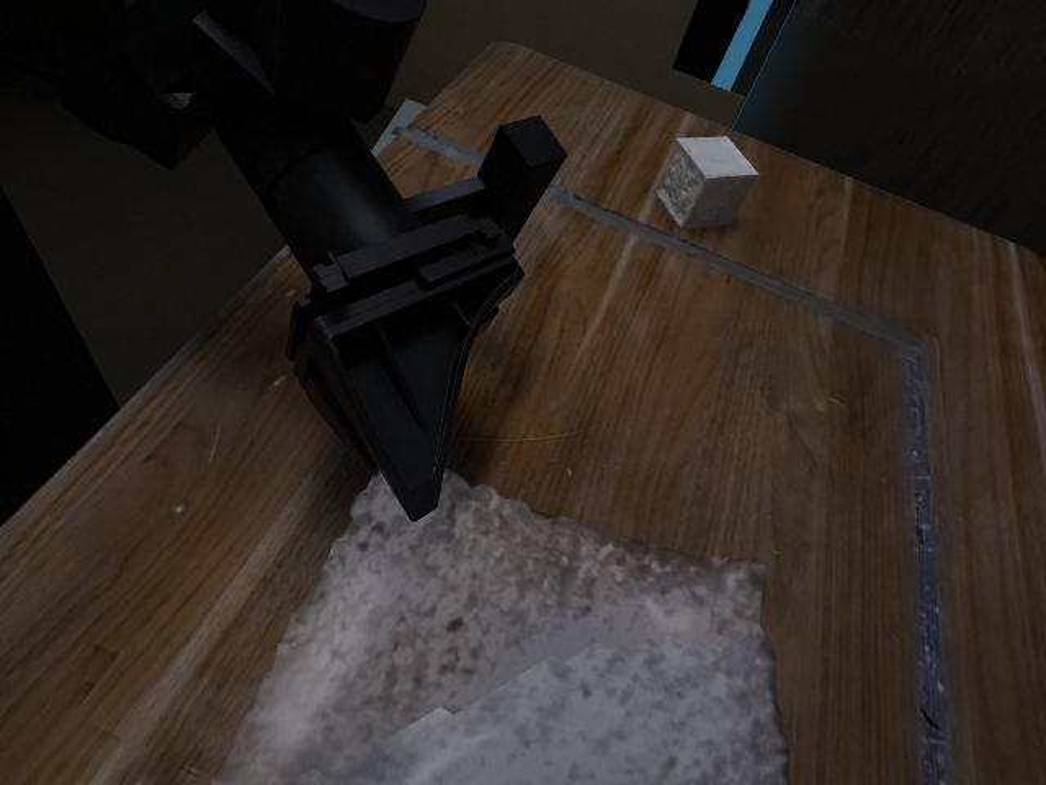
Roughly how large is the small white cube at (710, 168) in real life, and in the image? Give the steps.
Actual size ≈ 8.5 cm
Endpoints: (678, 226), (728, 138)
Size in pixels = √((728 − 678)² + (226 − 138)²) = 101 px
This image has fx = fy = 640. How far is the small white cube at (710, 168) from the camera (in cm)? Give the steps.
Distance from the camera = focal length × actual size / size in pixels = 640 × 8.5 / 101 = 53.9 cm
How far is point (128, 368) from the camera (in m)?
1.346
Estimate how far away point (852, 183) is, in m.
0.648
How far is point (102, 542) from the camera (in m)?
0.308
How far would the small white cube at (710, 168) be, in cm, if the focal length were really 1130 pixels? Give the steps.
Distance from the camera = focal length × actual size / size in pixels = 1130 × 8.5 / 101 = 95.1 cm
